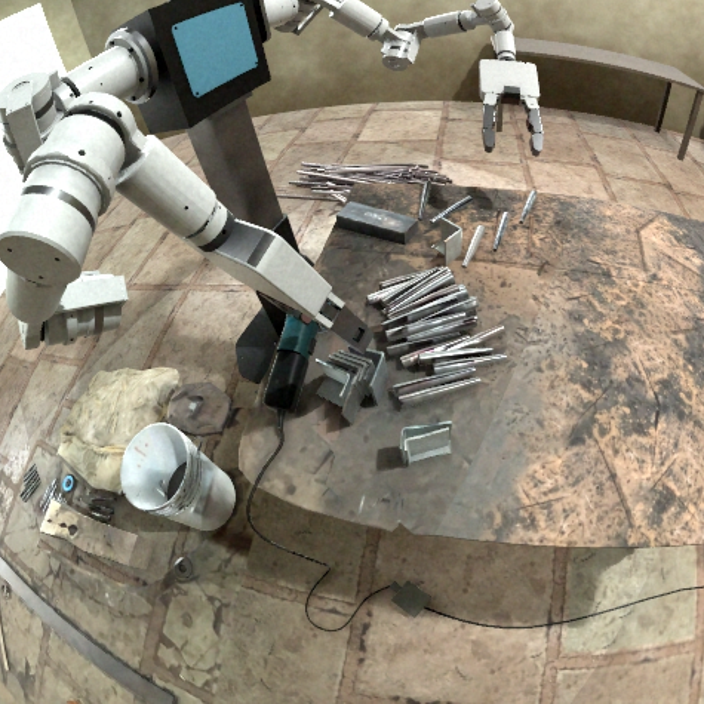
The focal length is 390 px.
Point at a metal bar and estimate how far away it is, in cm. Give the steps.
Position in the image: (486, 350)
Opposite edges: (417, 359), (493, 350)
Apparent span = √((493 − 417)² + (359 − 350)²) = 77 px
Actual span ≈ 14.8 cm
Distance from the camera = focal length × actual span / apparent span = 390 × 14.8 / 77 = 75.0 cm
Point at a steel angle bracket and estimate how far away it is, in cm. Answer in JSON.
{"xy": [337, 383], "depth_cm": 70.8}
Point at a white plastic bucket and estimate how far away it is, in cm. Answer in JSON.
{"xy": [181, 491], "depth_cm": 101.4}
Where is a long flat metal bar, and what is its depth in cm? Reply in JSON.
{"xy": [116, 666], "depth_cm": 89.4}
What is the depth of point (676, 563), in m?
1.03
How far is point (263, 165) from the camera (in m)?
0.90
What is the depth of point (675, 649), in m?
0.84
